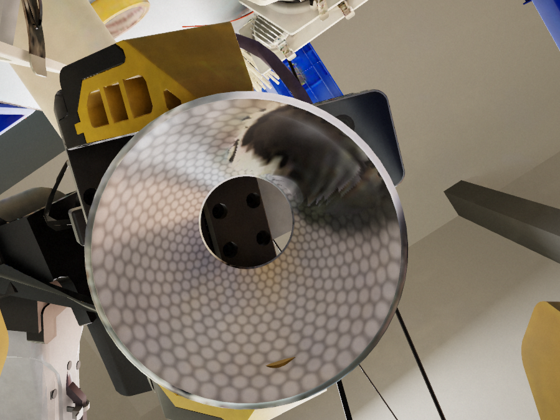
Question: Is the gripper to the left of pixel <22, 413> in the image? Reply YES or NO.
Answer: NO.

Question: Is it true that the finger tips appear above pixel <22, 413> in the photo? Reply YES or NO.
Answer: YES.

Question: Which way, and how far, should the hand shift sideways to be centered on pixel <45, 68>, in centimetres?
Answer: left 11.6

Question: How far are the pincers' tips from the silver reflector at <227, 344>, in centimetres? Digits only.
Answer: 5.5

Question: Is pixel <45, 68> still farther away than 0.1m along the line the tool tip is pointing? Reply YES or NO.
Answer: YES.

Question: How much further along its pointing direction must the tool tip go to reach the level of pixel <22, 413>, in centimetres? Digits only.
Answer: 12.0

